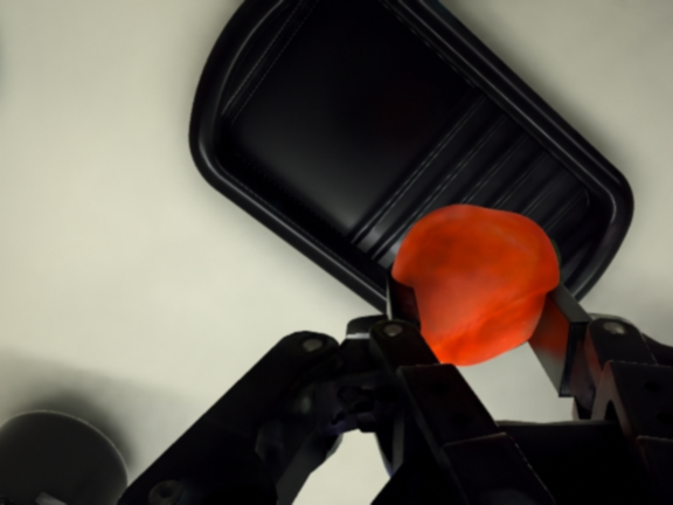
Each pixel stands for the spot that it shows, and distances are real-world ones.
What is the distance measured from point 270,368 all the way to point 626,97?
0.962 feet

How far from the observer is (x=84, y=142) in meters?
0.337

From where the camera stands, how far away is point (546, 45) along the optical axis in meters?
0.301

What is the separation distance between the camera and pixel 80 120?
33.3 centimetres

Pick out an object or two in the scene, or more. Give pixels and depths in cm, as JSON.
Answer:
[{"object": "red toy fruit", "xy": [478, 304], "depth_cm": 14.3}]

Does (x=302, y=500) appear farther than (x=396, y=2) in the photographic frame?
Yes

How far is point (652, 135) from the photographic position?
0.316 m

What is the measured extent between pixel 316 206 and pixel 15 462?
25.2 centimetres

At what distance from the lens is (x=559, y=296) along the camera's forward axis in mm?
144

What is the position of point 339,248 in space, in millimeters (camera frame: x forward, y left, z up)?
(329, -2, 3)

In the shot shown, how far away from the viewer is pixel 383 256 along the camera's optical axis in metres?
0.353

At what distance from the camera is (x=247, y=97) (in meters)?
0.319

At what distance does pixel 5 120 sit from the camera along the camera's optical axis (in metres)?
0.335

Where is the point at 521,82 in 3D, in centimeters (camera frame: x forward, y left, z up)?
(28.3, -9.8, 9.0)

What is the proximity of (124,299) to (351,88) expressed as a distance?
0.692ft

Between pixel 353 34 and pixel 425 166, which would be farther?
pixel 425 166

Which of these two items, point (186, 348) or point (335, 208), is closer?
point (335, 208)

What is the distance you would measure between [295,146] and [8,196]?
0.189m
